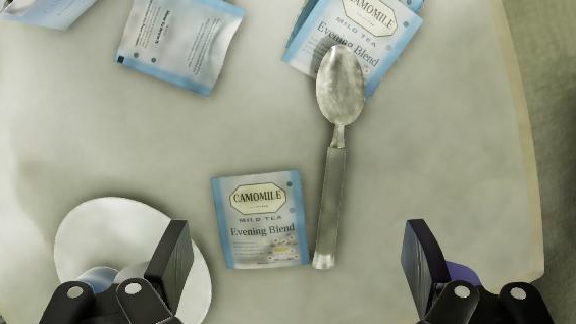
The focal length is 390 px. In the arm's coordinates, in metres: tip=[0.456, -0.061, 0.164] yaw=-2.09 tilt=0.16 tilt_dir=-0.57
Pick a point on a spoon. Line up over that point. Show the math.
Spoon: pixel (331, 99)
Where the gripper would land: (297, 158)
Error right in the image ≈ 0.024 m
Error up in the image ≈ 0.043 m
Image right, in the arm's axes = (cos(yaw), sin(yaw)) = (cos(-2.09), sin(-2.09)) = (-0.496, -0.868)
Image up, in the arm's axes = (-sin(yaw), cos(yaw)) = (0.868, -0.496)
Move = error right × image right + error up × image up = 0.024 × (-0.496, -0.868) + 0.043 × (0.868, -0.496) = (0.025, -0.042) m
New position = tip + move = (0.456, -0.061) + (0.025, -0.042) = (0.481, -0.103) m
Distance to move = √(0.025² + (-0.042)²) = 0.049 m
Lined up already (within 0.02 m)? 0.049 ≥ 0.02, so no
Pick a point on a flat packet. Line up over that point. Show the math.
Flat packet: pixel (259, 237)
Where the gripper would land: (297, 158)
Error right in the image ≈ -0.028 m
Error up in the image ≈ -0.060 m
Image right, in the arm's axes = (cos(yaw), sin(yaw)) = (cos(-2.09), sin(-2.09)) = (-0.496, -0.868)
Image up, in the arm's axes = (-sin(yaw), cos(yaw)) = (0.868, -0.496)
Move = error right × image right + error up × image up = -0.028 × (-0.496, -0.868) + (-0.060) × (0.868, -0.496) = (-0.038, 0.054) m
New position = tip + move = (0.456, -0.061) + (-0.038, 0.054) = (0.418, -0.007) m
Distance to move = √((-0.038)² + 0.054²) = 0.066 m
Lined up already (within 0.02 m)? 0.066 ≥ 0.02, so no
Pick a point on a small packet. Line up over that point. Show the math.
Small packet: pixel (175, 41)
Where the gripper would land: (297, 158)
Error right in the image ≈ -0.083 m
Error up in the image ≈ 0.084 m
Image right, in the arm's axes = (cos(yaw), sin(yaw)) = (cos(-2.09), sin(-2.09)) = (-0.496, -0.868)
Image up, in the arm's axes = (-sin(yaw), cos(yaw)) = (0.868, -0.496)
Move = error right × image right + error up × image up = -0.083 × (-0.496, -0.868) + 0.084 × (0.868, -0.496) = (0.114, 0.030) m
New position = tip + move = (0.456, -0.061) + (0.114, 0.030) = (0.570, -0.031) m
Distance to move = √(0.114² + 0.030²) = 0.118 m
Lined up already (within 0.02 m)? 0.118 ≥ 0.02, so no
